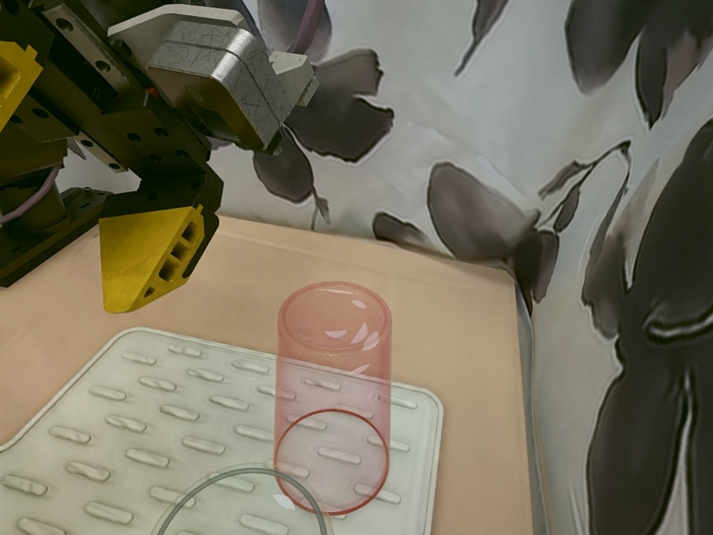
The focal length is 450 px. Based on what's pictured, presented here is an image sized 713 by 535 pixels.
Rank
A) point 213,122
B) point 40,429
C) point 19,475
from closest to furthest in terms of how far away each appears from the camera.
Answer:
point 213,122
point 19,475
point 40,429

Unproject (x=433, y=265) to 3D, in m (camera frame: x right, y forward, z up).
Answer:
(0.095, 0.558, 0.002)

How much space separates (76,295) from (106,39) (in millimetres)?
372

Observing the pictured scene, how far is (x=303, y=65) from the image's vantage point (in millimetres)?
209

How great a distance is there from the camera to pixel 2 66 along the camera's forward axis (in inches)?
5.81

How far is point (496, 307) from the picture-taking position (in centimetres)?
49.6

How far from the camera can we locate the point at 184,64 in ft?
0.533

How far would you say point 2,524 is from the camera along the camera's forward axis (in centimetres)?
28.9

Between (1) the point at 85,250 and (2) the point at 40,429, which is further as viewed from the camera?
(1) the point at 85,250

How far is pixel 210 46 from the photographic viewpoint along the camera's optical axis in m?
0.162

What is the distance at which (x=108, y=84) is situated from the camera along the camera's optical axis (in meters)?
0.212

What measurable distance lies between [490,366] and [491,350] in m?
0.022

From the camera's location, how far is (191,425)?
35.5 centimetres

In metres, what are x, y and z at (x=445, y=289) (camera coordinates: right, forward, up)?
(0.102, 0.519, -0.025)

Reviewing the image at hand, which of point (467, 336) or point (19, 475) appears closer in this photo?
point (19, 475)

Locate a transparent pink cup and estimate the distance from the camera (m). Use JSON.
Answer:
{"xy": [347, 320], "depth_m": 0.254}

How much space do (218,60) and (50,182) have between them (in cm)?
45.7

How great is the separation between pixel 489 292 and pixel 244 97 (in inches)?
16.21
